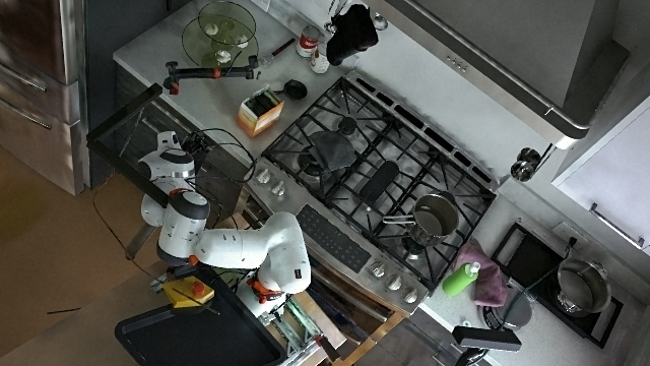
Looking at this photo, what's the depth of the green bottle @ (465,270)? Roughly is fine. I'd say 2.2 m.
From the camera, how far is the steel pot @ (568,292)? Roughly is fine. Around 2.4 m.
What's the distance to the pink cloth @ (496,288) from the camera position? Roughly is fine. 2.3 m from the camera.
